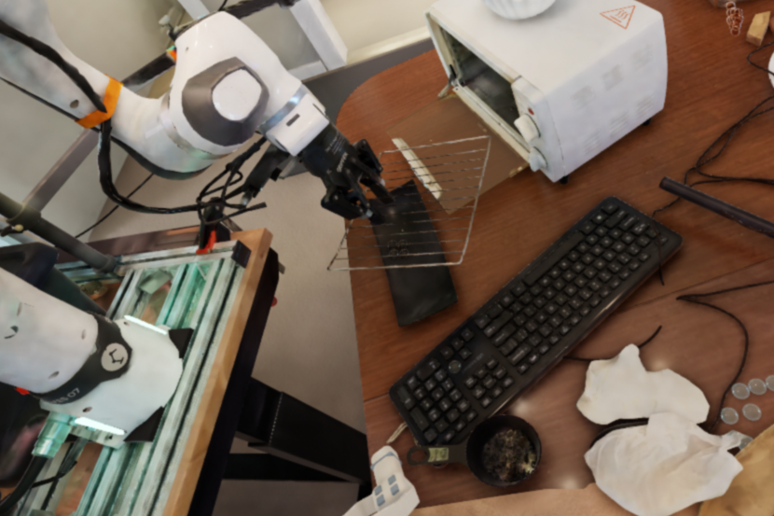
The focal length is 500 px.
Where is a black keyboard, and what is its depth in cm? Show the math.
Pixel: (571, 305)
Opposite edges: (411, 431), (650, 219)
Apparent size = √((650 - 411)² + (431 - 219)²) = 319 px
Real size ≈ 44.7 cm
Depth = focal length × real size / apparent size = 500 × 44.7 / 319 = 70.1 cm
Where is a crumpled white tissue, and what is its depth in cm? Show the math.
Pixel: (638, 478)
Opposite edges: (607, 495), (691, 382)
Apparent size = √((691 - 607)² + (495 - 382)²) = 141 px
Real size ≈ 16.4 cm
Depth = focal length × real size / apparent size = 500 × 16.4 / 141 = 58.2 cm
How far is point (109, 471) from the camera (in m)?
0.711
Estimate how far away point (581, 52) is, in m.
0.706
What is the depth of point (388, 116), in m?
1.096
